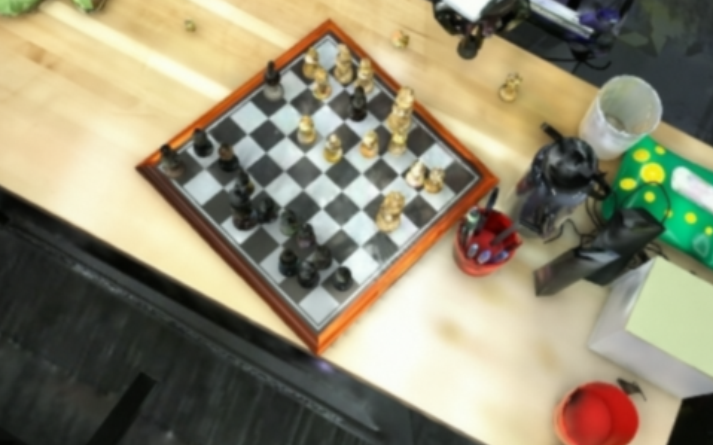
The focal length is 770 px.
Is the red mug at x=582, y=421 in front of point x=414, y=55, as seen from the camera? Return a boolean.
True
Kindly provide the distance between the red mug at x=582, y=421 and the box at x=661, y=343. Use millimeters.
Approximately 182 millimetres.
What depth does the camera see the dark rectangular block at x=561, y=267 at? Use millimeters.
About 1002 millimetres from the camera.
What's the camera's distance to the box at x=661, y=343? Use millimeters.
The camera is 946 millimetres from the box at x=661, y=343.
